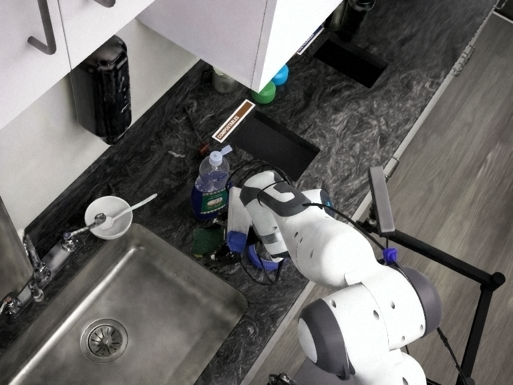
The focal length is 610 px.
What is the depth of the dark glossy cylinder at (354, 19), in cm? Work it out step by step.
Actual size ≈ 6.7 cm
Edges: (344, 16), (363, 22)
Size in the image = √((363 - 344)² + (22 - 16)²) = 20 px
Distance from the camera = focal length × actual size / size in the image = 610 × 6.7 / 20 = 204.3 cm
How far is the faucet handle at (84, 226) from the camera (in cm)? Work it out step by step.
Actual size ≈ 11.5 cm
Edges: (64, 239), (105, 215)
Size in the image = √((105 - 64)² + (239 - 215)²) = 48 px
Distance from the camera = focal length × actual size / size in the image = 610 × 11.5 / 48 = 146.1 cm
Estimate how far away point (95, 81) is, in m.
1.174
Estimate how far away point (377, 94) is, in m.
1.949
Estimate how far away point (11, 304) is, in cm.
141.7
